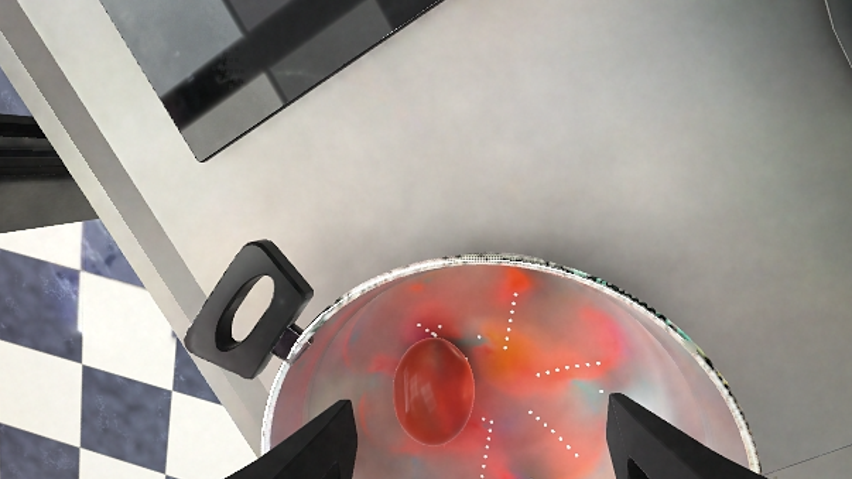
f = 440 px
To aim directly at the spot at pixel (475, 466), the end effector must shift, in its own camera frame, down.
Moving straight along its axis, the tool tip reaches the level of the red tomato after 12.5cm.
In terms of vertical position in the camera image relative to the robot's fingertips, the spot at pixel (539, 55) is further up.
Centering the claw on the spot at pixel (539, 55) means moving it 4.4cm right and 9.3cm up.
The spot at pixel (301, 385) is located 16.1cm from the end effector's fingertips.
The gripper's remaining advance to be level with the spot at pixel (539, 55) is 23.8cm.
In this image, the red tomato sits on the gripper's left.
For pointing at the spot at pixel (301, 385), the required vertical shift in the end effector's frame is down.
